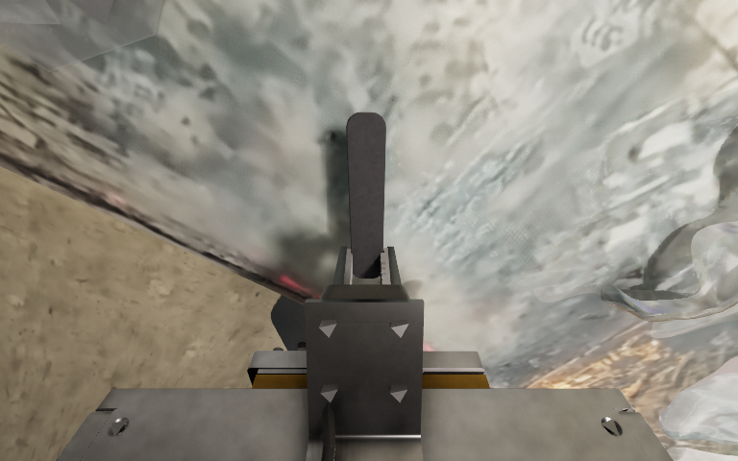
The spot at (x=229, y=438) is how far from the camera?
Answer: Somewhere near 8.0 cm.
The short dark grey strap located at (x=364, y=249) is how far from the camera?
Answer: Somewhere near 16.8 cm.
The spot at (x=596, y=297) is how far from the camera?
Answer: Somewhere near 26.0 cm.
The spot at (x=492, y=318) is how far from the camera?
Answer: Somewhere near 27.3 cm.
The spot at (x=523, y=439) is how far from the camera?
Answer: Somewhere near 8.0 cm.
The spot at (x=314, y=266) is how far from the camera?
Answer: Somewhere near 24.5 cm.
